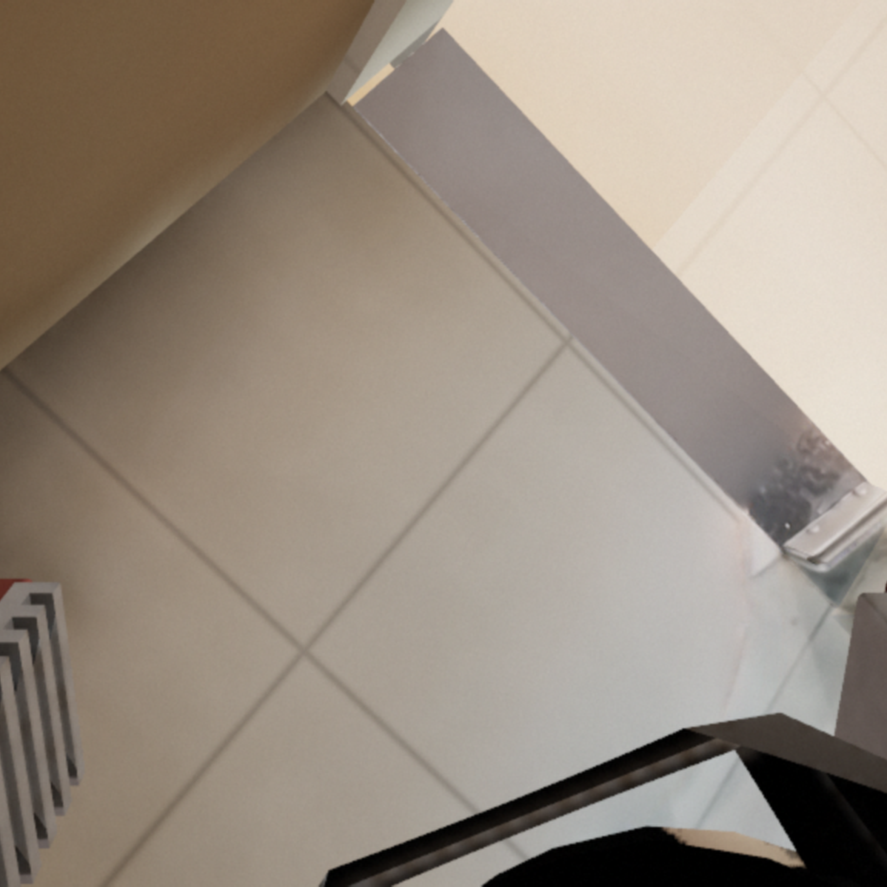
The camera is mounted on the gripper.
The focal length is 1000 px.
In the wrist camera image, what side-to-side and up-down translation aligns the tool tip with the spot at (6, 56)?
The gripper is lined up with the spot at (6, 56) once it moves 18.4 cm to the left and 6.2 cm up.
what's the forward distance to the spot at (6, 56) from the fingertips along the approach axis
Along the gripper's pointing direction, the spot at (6, 56) lies ahead of the fingertips by 39.9 cm.
